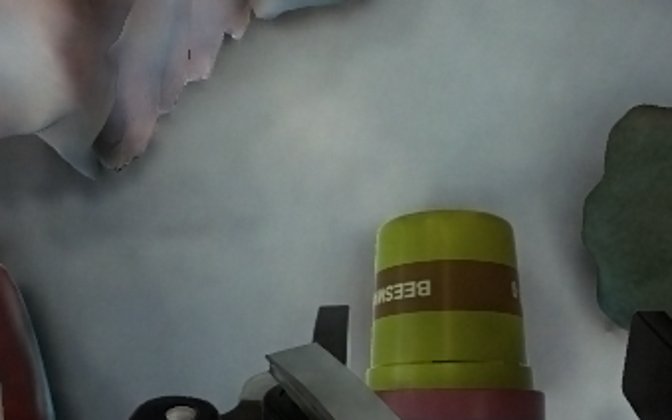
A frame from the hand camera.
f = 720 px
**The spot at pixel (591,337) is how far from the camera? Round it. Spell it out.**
twenty-two centimetres

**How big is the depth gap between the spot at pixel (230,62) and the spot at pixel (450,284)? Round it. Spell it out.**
six centimetres

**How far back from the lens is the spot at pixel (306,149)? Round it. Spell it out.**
twenty-three centimetres

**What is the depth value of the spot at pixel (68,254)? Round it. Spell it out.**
twenty-three centimetres

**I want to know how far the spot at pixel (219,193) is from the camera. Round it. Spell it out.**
twenty-three centimetres

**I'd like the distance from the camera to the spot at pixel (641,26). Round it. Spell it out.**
twenty-four centimetres

